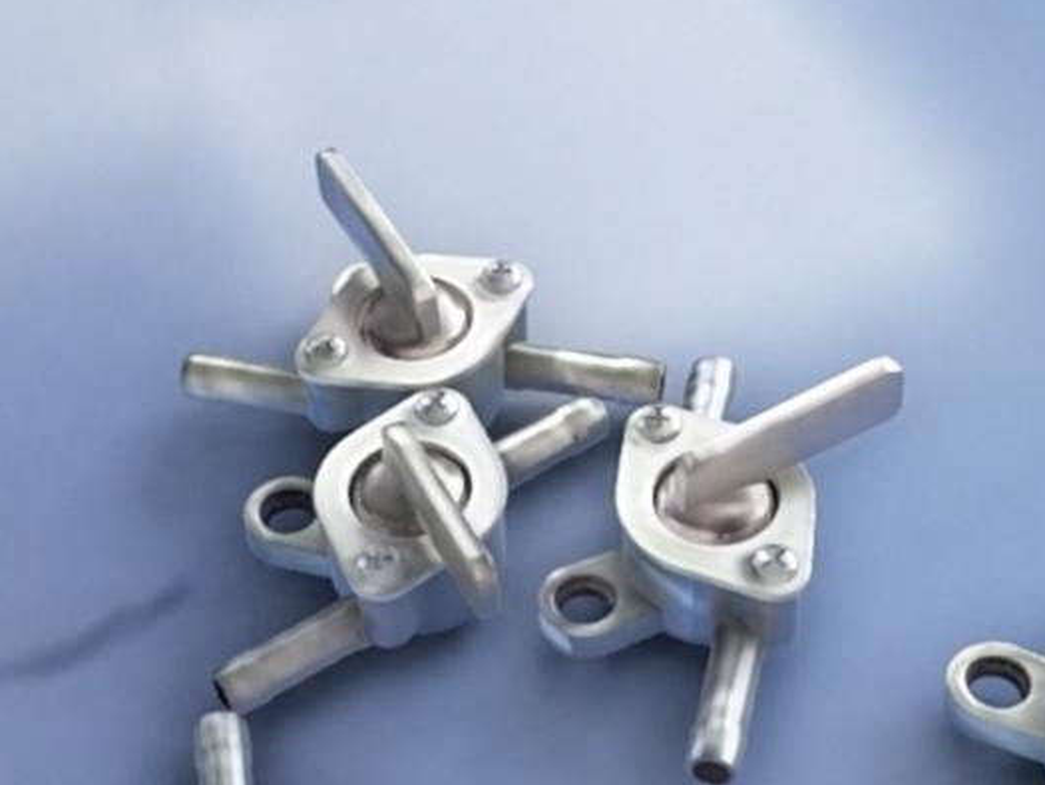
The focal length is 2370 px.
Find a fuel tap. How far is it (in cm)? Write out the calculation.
Pixel: (411, 566)
Opposite edges: (362, 428), (441, 631)
Size in the image = sqrt((441 - 362)**2 + (631 - 428)**2) = 218 px
True size ~ 2.4 cm
Distance = focal length * true size / size in the image = 2370 * 2.4 / 218 = 26.1 cm
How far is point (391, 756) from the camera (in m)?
0.253
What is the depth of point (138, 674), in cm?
26.3
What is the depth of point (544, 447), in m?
0.271
